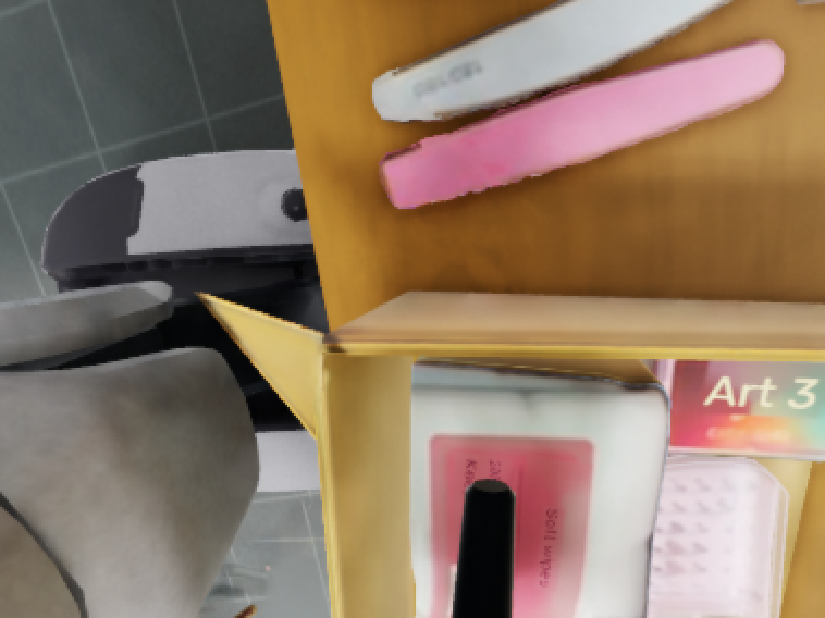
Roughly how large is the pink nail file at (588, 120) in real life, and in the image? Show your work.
Physical size ≈ 18.1 cm
Opposite edges: (385, 188), (783, 56)
Size in the image = √((783 - 385)² + (188 - 56)²) = 419 px
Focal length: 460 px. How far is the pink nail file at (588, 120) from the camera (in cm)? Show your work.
Depth = focal length × physical size / size in the image = 460 × 18.1 / 419 = 19.9 cm
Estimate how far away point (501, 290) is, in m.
0.236
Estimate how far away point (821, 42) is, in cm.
19.3
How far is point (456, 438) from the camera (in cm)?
17.4
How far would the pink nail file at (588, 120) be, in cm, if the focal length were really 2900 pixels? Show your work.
Depth = focal length × physical size / size in the image = 2900 × 18.1 / 419 = 125.3 cm
